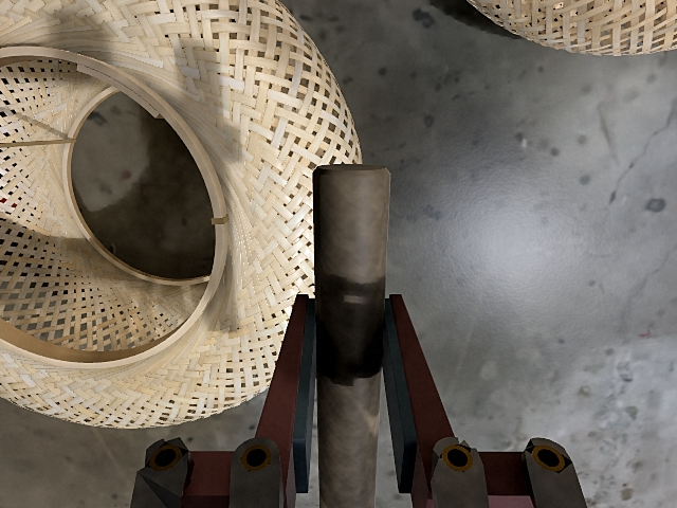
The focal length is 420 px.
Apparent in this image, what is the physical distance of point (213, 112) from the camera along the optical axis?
285 millimetres

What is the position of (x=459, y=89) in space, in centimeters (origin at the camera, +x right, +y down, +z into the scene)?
(14.4, -19.6, 50.1)

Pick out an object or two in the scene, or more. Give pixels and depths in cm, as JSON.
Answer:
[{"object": "large round bamboo basket", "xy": [171, 68], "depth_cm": 27.7}, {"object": "stick", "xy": [346, 224], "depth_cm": 12.1}]

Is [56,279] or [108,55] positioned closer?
[108,55]

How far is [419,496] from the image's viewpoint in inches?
3.66

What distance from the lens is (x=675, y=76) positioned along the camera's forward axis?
49.5cm

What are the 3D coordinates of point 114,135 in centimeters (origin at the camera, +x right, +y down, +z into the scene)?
(-27.6, -14.6, 51.9)

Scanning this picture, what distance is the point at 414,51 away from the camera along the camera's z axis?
19.25 inches

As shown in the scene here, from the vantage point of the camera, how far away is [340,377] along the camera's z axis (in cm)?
13.7

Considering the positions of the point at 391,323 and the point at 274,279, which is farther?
the point at 274,279

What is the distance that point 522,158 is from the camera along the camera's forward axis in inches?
20.60

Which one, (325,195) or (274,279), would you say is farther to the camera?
(274,279)

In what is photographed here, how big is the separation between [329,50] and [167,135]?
222mm

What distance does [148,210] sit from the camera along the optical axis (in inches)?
21.47

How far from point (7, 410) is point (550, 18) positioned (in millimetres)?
855

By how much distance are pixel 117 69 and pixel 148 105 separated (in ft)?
0.106

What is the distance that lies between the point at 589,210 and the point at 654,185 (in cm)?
8.2

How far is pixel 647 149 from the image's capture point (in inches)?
20.44
